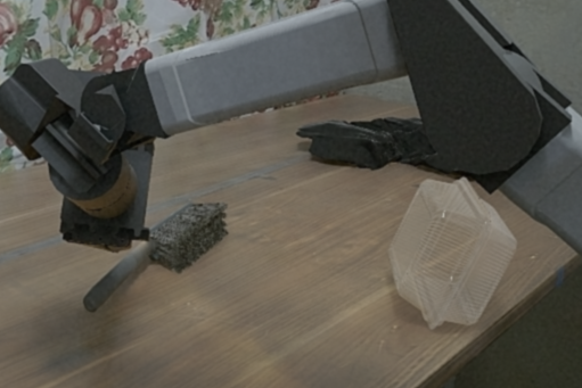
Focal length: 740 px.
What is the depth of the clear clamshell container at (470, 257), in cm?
74.6
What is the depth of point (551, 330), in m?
1.550
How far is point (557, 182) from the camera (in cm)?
41.4
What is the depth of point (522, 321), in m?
1.594
